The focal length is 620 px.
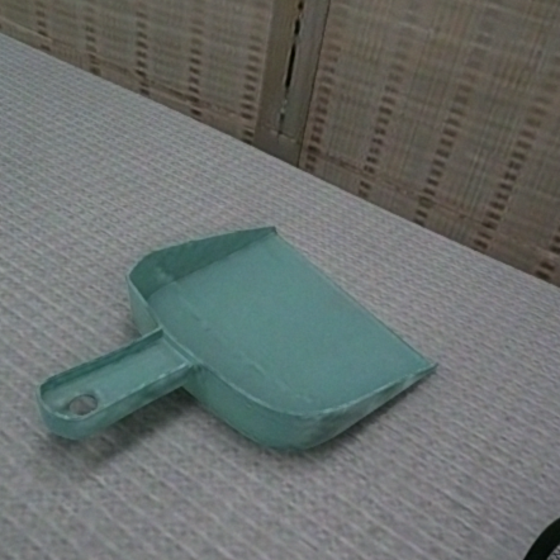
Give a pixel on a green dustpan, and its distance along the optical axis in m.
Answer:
(219,311), 0.333 m

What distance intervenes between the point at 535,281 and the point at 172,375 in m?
0.26

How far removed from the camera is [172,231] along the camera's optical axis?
1.273ft

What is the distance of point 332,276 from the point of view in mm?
374

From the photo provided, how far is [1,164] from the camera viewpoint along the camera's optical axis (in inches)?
16.59

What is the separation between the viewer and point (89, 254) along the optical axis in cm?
35.9

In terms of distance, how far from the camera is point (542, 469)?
0.28 meters

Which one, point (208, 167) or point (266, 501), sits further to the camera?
point (208, 167)

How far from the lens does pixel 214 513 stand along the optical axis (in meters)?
0.24

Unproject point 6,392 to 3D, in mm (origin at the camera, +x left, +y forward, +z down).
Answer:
(120, 275, 50)

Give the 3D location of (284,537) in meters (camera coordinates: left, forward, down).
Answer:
(-0.002, 0.239, 0.100)

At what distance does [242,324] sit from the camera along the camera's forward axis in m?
0.33

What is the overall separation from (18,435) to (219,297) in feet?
0.41

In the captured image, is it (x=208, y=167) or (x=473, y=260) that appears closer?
(x=473, y=260)

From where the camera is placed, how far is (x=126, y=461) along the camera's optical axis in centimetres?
25.5

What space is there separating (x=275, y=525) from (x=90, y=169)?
28.8 cm

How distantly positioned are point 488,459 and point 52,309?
22.5 centimetres

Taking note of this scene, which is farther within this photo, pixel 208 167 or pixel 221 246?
pixel 208 167
